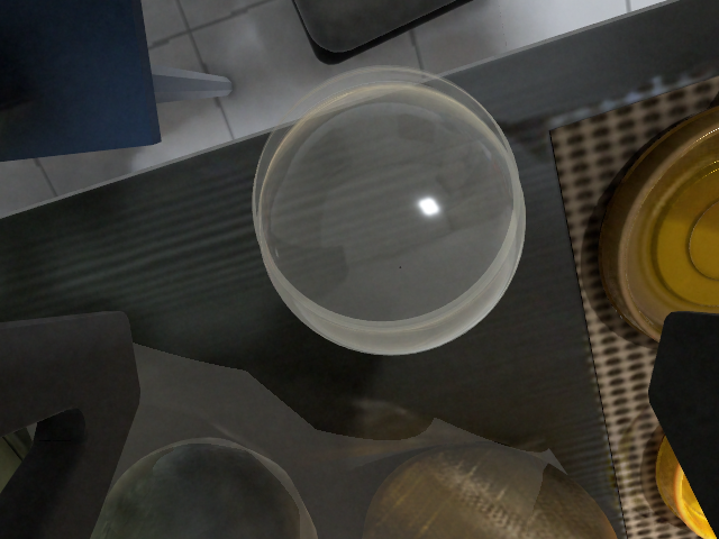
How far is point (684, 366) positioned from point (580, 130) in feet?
0.271

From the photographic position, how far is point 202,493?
12.3 cm

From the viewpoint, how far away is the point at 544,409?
16.5cm

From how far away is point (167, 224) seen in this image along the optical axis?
14.1 cm

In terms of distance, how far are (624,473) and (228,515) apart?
0.129 metres

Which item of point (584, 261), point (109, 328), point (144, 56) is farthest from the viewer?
point (144, 56)

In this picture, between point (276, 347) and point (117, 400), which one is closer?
point (117, 400)

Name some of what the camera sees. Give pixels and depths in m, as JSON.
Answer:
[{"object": "clear plastic dome", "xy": [331, 248], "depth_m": 0.097}]

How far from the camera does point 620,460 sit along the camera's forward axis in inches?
6.74

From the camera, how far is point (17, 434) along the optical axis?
16.5cm

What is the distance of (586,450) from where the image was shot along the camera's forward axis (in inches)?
6.72

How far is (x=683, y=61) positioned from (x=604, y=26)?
0.073 ft

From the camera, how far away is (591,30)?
4.96 inches

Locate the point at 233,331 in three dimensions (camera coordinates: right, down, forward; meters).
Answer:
(-0.037, 0.018, 0.153)

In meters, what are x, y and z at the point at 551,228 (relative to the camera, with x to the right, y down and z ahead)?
(0.052, -0.011, 0.144)

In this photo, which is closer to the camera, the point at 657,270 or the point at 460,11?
the point at 657,270

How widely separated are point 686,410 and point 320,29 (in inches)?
23.78

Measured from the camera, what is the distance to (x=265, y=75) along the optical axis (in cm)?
77.3
